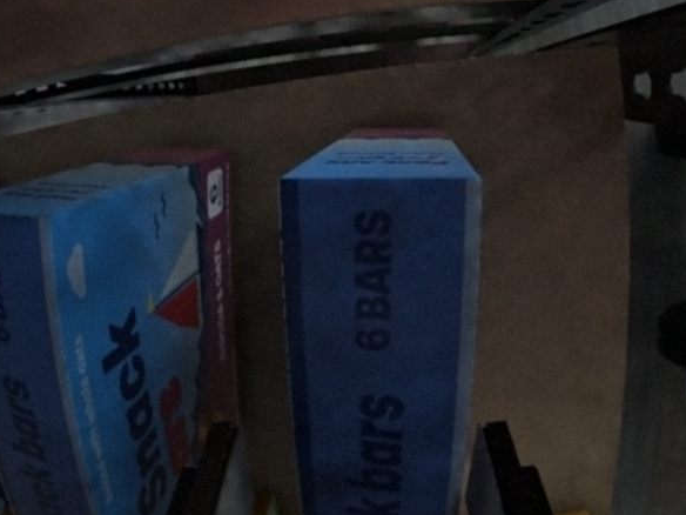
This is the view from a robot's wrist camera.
**Question:** Give an estimate of the distance between the point at [421, 71] and the point at [243, 141]. In centimeters, please.
**Answer:** 8.3 centimetres

**Question:** Quick one: how much further out is the point at [239, 129] than the blue box @ [403, 215] (centimeters)?
**Answer:** 13.6 centimetres

**Question:** closer to camera: the point at [85, 441] or the point at [472, 26]?
**Answer:** the point at [85, 441]

**Question:** Next: the point at [348, 413] or the point at [421, 71], which is closer to the camera?
**Answer:** the point at [348, 413]

